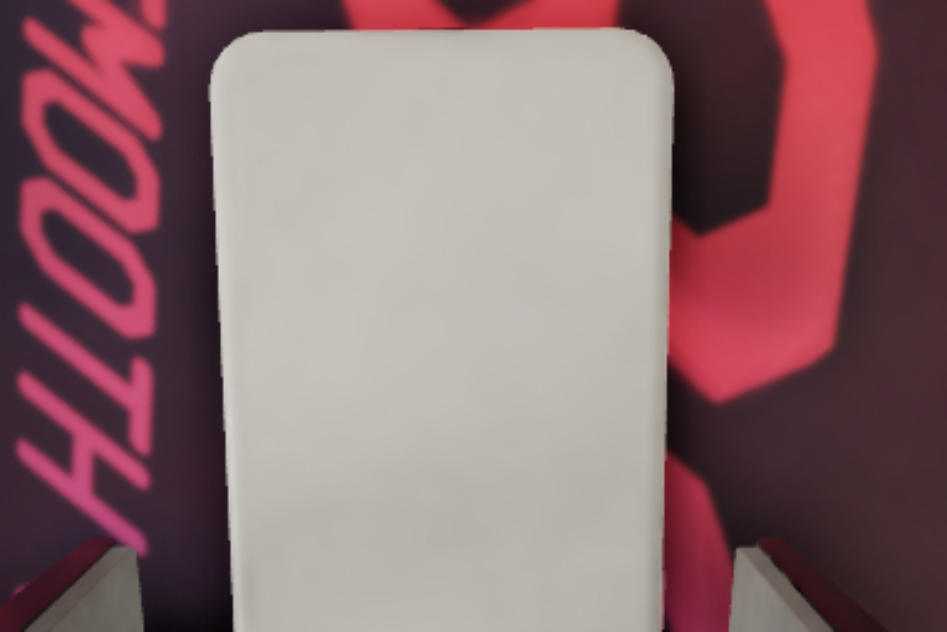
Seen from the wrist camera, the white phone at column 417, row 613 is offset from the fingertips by 3mm to the left.
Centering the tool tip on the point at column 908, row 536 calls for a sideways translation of 82mm to the right.
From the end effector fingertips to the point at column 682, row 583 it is 48mm.
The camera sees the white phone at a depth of 135mm.
